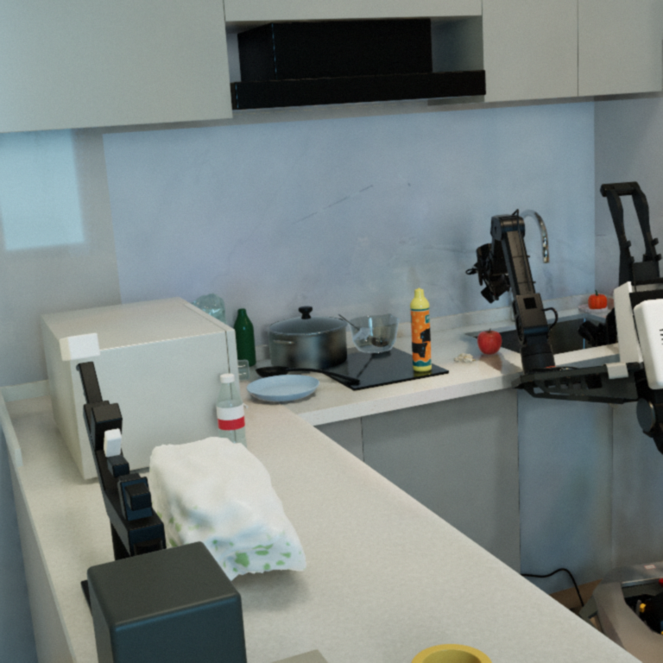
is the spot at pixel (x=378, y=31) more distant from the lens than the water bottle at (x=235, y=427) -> yes
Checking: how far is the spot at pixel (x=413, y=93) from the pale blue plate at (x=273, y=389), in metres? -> roughly 0.91 m
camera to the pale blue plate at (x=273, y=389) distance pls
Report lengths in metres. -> roughly 2.62 m
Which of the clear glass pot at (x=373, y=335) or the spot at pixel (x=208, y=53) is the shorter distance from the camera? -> the spot at pixel (x=208, y=53)
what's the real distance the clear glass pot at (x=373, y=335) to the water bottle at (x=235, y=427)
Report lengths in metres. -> roughly 0.93 m
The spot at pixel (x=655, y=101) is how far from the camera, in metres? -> roughly 3.04 m
